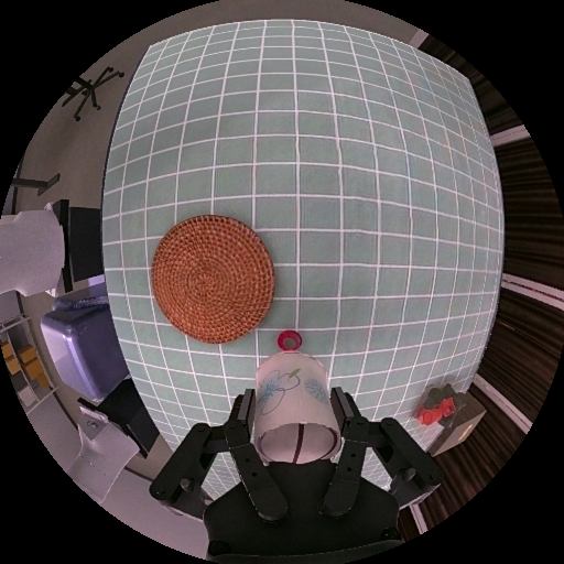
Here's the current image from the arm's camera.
**what depth is the spot at (x=269, y=194) at
(Unit: millimeters) Format: JSON**
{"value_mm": 198}

**Work out how far the brown woven round coaster seen at (x=236, y=273) is from the camera's viewpoint. (Unit: millimeters) Format: JSON**
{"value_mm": 208}

**Compute the depth of the clear box seen at (x=454, y=415) in camera coordinates. (Unit: millimeters) Format: JSON**
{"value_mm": 174}

